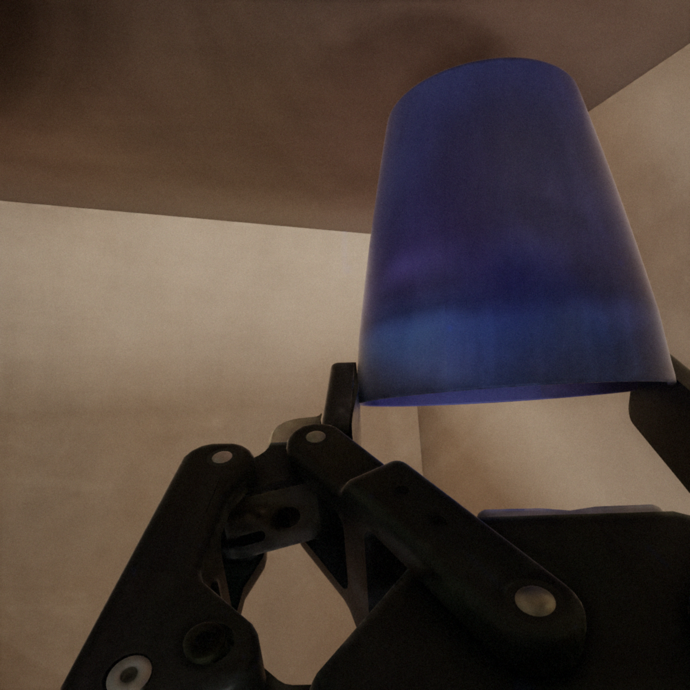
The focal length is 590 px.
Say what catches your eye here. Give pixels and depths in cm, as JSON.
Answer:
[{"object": "blue cup", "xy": [530, 244], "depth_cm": 12.0}]

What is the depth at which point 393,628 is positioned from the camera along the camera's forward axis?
77mm

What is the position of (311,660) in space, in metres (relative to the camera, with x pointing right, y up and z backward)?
(-0.017, -0.157, -0.292)

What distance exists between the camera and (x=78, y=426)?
267mm

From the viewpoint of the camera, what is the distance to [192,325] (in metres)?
0.296

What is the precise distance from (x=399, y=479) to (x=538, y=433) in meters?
0.173

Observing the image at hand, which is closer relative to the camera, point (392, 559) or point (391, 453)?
point (392, 559)

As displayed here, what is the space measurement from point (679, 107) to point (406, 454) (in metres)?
0.212

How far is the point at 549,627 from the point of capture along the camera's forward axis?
0.222ft

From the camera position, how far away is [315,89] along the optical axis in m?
0.201

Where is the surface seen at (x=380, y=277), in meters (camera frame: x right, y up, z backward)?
(0.008, 0.016, -0.140)

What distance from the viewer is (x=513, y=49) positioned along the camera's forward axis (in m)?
0.187

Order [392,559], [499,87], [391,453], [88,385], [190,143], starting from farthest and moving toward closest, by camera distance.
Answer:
[391,453] → [88,385] → [190,143] → [499,87] → [392,559]

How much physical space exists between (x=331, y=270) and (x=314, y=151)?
0.319ft

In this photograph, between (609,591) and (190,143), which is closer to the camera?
(609,591)

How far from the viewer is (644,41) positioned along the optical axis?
0.187m

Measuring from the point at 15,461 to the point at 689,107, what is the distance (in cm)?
29.2

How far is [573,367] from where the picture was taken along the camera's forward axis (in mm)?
113
